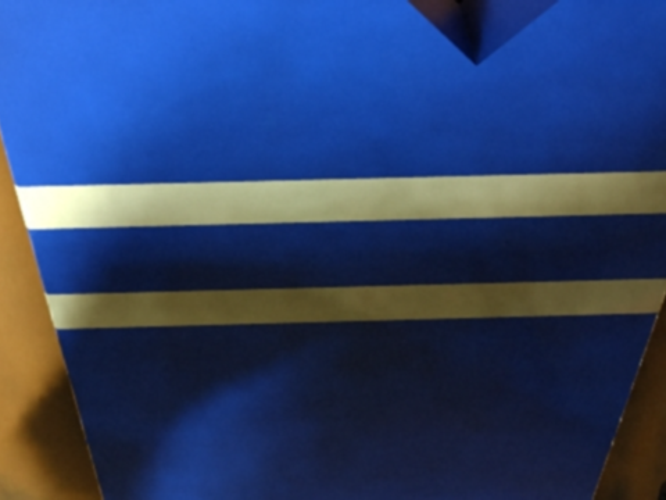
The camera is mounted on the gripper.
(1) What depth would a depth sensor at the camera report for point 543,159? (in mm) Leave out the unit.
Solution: 69
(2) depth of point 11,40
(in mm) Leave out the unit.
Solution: 60
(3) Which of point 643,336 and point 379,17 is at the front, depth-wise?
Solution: point 379,17
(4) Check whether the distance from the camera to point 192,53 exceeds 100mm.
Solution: no
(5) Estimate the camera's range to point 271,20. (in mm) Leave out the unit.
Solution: 60
